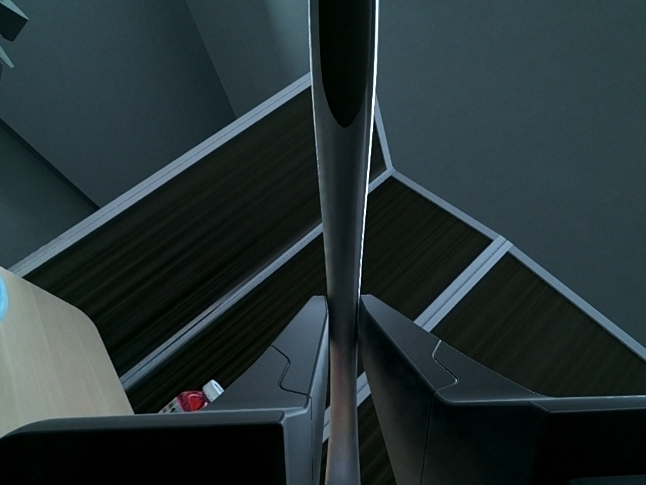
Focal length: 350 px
- Of the two, the metal ladle @ (344, 215) and the spot at pixel (520, 333), which is closest to the camera?
- the metal ladle @ (344, 215)
- Which is farther out, the spot at pixel (461, 343) or the spot at pixel (285, 227)?
- the spot at pixel (285, 227)
- Order the spot at pixel (349, 5) and the spot at pixel (328, 484) by distance to the camera: which is closest?
- the spot at pixel (349, 5)
- I want to know how far the spot at pixel (472, 316) is from the camera. Use centimeters. Roughly is fine.
- approx. 106 cm
- Please give distance of the spot at pixel (349, 5) from the metal ladle @ (344, 215). Use centimeters. Roughly is fine.
- approx. 5 cm
